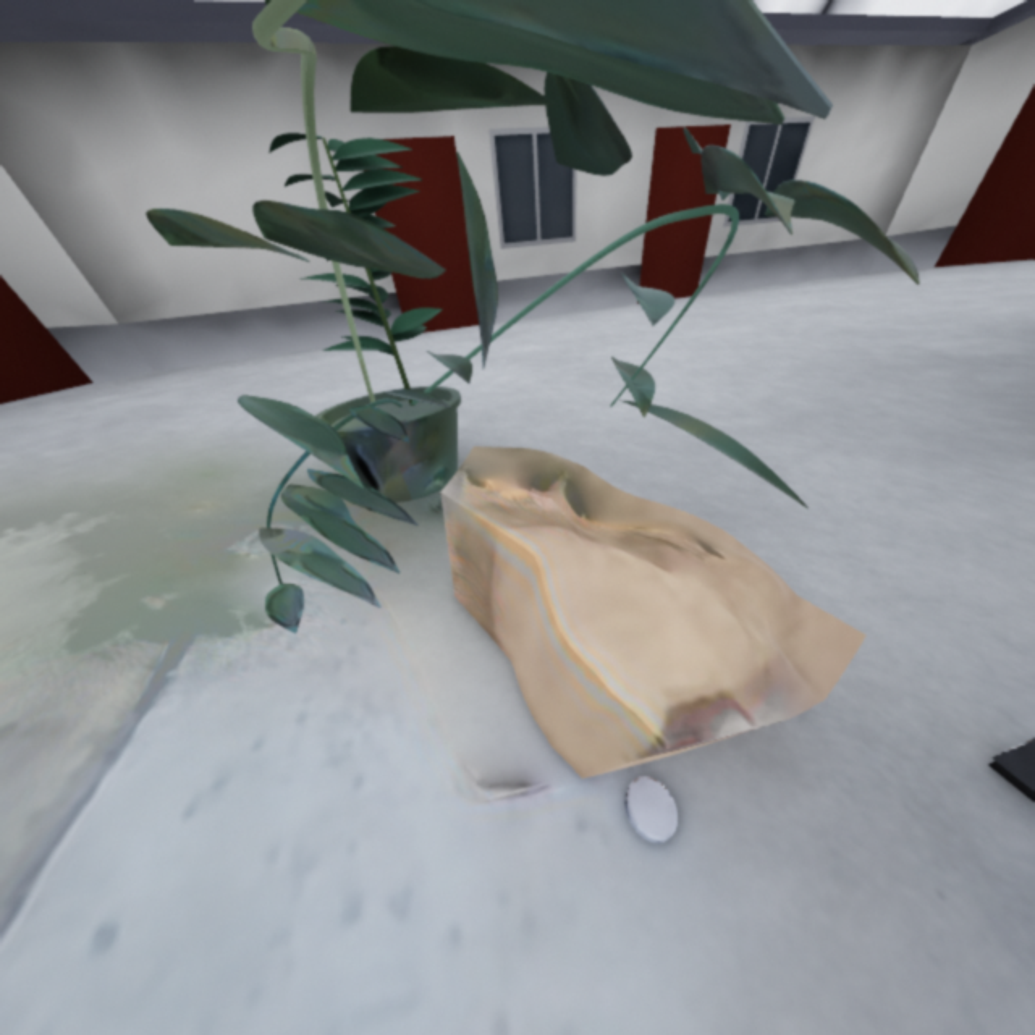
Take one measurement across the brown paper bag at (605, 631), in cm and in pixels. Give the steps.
Actual size ~ 26.2 cm
Edge pixels: (537, 724), (692, 514)
Apparent size = sqrt((692 - 537)**2 + (724 - 514)**2) = 261 px
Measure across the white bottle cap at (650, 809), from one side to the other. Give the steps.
Actual size ~ 3.8 cm
Edge pixels: (629, 820), (672, 799)
Apparent size = sqrt((672 - 629)**2 + (820 - 799)**2) = 48 px
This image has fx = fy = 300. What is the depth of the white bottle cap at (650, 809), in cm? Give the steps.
Depth = focal length * actual size / apparent size = 300 * 3.8 / 48 = 23.8 cm
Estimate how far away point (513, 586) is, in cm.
28.6
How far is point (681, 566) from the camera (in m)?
0.25
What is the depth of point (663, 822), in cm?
23.4
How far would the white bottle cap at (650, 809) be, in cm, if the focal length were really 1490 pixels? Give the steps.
Depth = focal length * actual size / apparent size = 1490 * 3.8 / 48 = 118.0 cm
